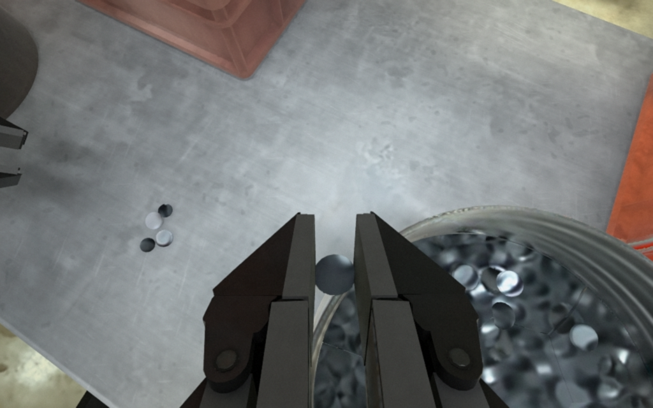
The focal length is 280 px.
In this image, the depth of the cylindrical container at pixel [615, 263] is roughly 15.6 cm.
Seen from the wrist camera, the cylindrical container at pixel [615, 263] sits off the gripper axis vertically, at 4.1 cm down.
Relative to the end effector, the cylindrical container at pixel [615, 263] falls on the right.
